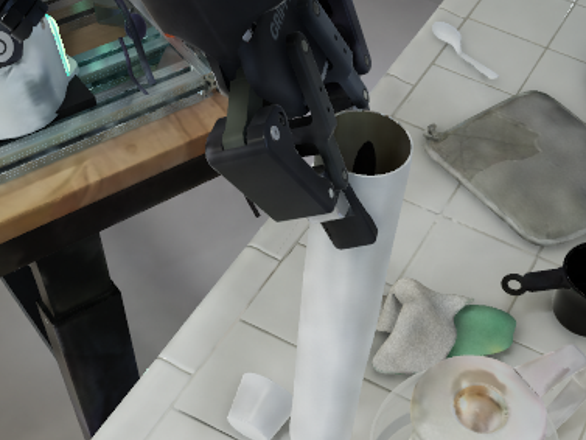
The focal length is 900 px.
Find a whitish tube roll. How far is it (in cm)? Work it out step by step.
Location: (342, 342)
Opposite edges: (303, 275), (382, 292)
Span in the image = sqrt((382 - 303)^2 + (292 - 275)^2) = 81 px
Actual span: about 4.3 cm
Distance = focal length * actual span / span in the image = 900 * 4.3 / 81 = 47.8 cm
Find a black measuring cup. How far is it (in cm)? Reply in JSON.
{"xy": [579, 305], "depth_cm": 84.8}
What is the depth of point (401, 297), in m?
0.845
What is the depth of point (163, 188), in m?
1.117
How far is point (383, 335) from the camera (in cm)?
86.4
